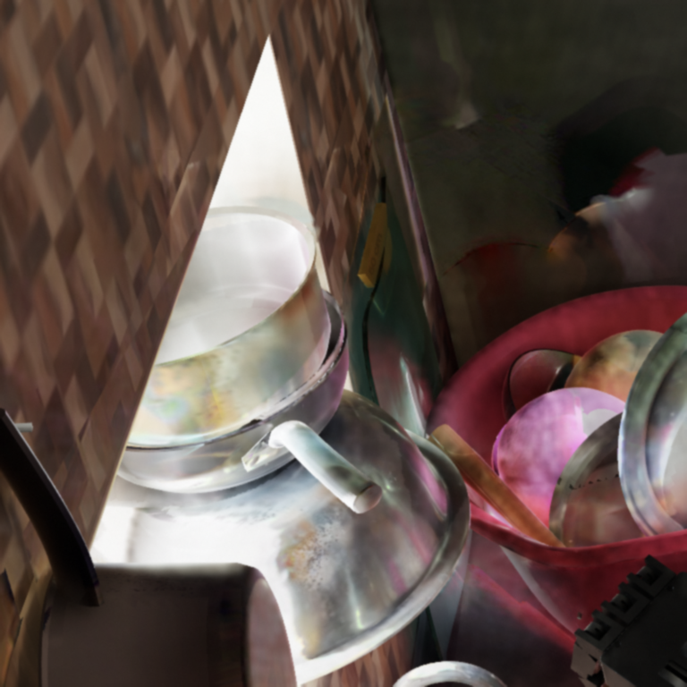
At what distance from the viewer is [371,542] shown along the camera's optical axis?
180.8 centimetres

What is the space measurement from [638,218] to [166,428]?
80.3cm

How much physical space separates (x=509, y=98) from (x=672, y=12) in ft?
0.64

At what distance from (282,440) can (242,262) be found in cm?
26.3

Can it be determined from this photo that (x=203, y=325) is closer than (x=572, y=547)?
Yes

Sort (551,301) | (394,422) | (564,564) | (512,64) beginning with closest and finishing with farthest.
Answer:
1. (394,422)
2. (564,564)
3. (512,64)
4. (551,301)

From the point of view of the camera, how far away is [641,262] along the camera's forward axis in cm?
242.1

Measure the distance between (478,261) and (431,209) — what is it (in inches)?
3.24

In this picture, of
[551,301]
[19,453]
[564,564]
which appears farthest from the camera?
[551,301]

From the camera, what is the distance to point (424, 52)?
2.31 meters

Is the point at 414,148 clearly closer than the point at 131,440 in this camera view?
No

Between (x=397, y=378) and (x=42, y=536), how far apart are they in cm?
101.1

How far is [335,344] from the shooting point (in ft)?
6.06

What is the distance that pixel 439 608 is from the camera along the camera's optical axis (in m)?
2.26

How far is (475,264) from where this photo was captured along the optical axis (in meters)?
2.45

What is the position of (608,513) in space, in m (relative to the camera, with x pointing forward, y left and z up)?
(2.105, -0.253, -0.162)

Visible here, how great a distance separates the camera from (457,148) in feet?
7.78

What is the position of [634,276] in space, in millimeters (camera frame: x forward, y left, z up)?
(2433, -321, 73)

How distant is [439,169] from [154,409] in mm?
722

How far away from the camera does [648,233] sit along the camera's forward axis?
240.0 centimetres

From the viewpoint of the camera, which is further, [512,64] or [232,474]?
[512,64]

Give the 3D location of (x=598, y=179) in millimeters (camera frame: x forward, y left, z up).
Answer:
(2370, -274, 176)

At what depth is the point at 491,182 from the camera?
7.837 feet
